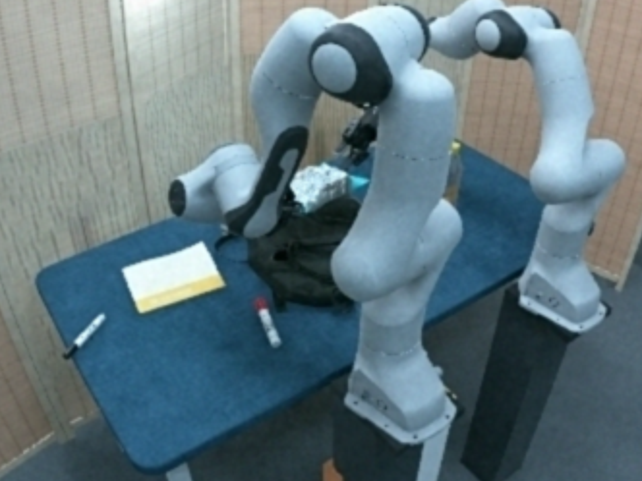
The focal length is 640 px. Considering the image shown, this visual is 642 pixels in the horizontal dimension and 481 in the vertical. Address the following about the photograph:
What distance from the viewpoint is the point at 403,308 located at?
1051mm

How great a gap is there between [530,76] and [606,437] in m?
1.359

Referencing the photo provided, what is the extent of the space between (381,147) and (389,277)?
19.3 centimetres

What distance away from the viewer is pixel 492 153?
2.484 meters

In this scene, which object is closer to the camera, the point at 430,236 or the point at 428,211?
the point at 428,211

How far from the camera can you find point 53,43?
135.4 cm

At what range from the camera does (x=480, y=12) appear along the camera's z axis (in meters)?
1.293

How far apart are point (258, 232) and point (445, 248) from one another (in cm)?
32.3

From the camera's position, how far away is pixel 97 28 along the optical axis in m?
1.403

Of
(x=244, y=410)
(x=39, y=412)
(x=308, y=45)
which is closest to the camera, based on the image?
(x=308, y=45)

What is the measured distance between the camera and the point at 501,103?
2.353 metres

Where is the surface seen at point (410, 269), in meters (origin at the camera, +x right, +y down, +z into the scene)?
(0.137, 0.044, 0.967)

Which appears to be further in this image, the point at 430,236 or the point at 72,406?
the point at 72,406

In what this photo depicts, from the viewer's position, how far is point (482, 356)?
7.460ft

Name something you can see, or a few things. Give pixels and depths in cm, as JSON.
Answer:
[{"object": "notebook", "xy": [194, 269], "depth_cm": 150.2}]

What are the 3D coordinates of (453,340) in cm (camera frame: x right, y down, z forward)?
(49.6, 37.7, 234.1)

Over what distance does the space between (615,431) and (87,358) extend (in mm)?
1704

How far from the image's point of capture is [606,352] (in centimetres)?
227.7
